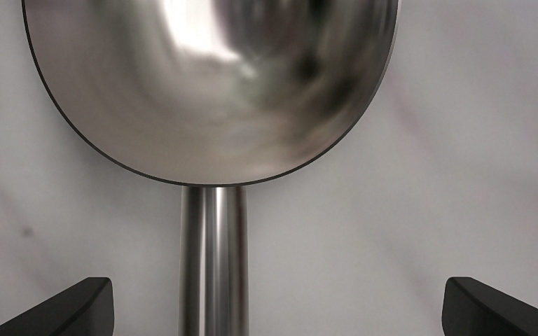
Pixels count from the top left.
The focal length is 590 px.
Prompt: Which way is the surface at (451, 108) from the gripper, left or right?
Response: right

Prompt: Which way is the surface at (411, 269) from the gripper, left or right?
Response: right

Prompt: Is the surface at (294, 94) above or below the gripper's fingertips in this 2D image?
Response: above

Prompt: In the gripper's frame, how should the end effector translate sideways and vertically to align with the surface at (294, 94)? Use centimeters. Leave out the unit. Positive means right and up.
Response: 0.9, 2.2

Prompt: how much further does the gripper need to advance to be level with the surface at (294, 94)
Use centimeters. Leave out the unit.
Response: 9.1

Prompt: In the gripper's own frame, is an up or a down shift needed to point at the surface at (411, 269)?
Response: down

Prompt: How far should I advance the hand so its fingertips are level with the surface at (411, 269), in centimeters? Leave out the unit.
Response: 10.3

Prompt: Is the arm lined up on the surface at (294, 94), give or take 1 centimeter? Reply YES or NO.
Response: NO

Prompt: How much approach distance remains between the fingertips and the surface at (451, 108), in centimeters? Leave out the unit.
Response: 11.4

